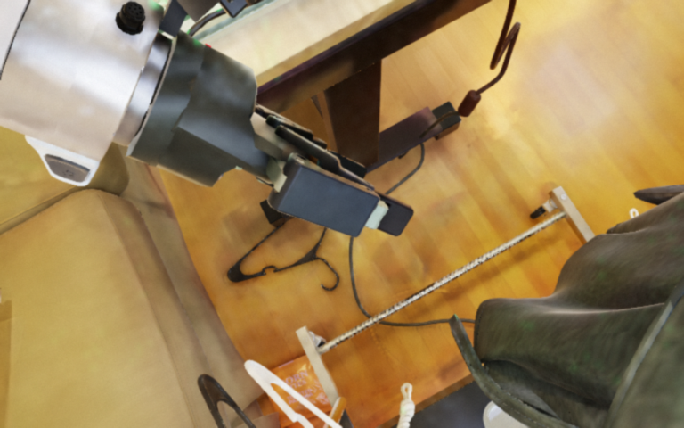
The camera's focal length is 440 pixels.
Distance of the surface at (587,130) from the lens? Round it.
120 cm
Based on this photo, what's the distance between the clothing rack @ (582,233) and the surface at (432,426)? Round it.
63 cm
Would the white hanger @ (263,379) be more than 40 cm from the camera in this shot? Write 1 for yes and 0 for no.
1
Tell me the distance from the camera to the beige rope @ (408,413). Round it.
48 cm
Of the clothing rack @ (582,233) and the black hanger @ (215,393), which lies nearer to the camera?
the black hanger
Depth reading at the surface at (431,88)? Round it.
127 cm
